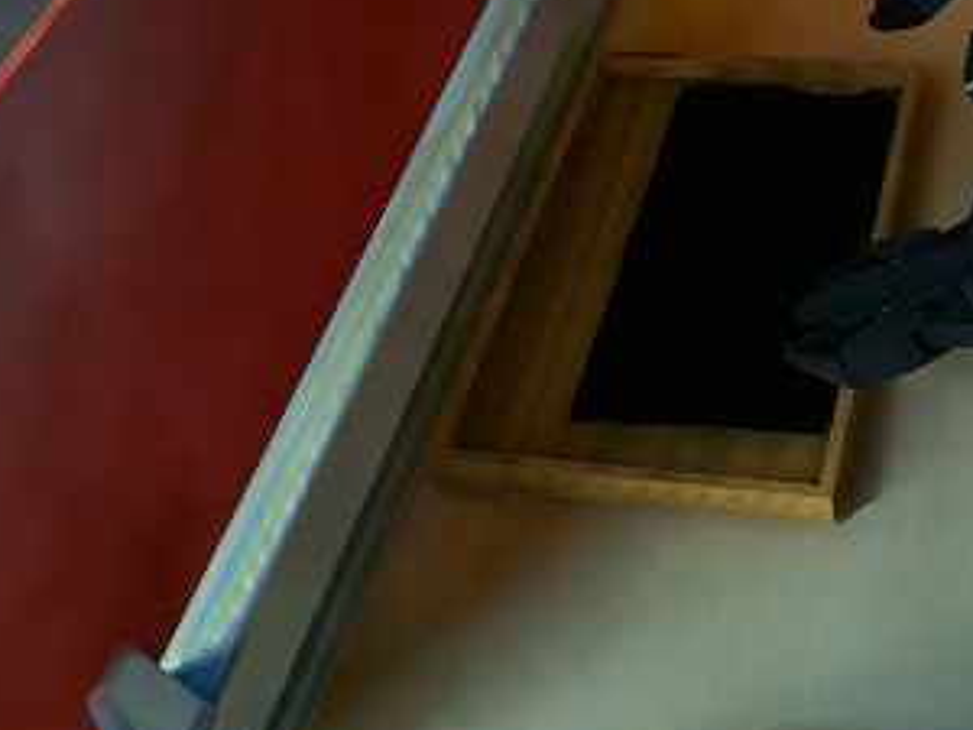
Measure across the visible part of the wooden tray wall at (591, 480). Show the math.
True span ≈ 22.3 cm
Edges: (441, 465), (816, 503)
Apparent span = √((816 − 441)² + (503 − 465)²) = 377 px
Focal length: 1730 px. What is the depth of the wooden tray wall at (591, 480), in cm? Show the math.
Distance from the camera = focal length × true span / apparent span = 1730 × 22.3 / 377 = 102.3 cm
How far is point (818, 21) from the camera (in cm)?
131.3
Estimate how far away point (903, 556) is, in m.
0.954
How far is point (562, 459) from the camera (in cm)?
102.5
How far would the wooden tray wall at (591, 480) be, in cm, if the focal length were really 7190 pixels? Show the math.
Distance from the camera = focal length × true span / apparent span = 7190 × 22.3 / 377 = 425.3 cm
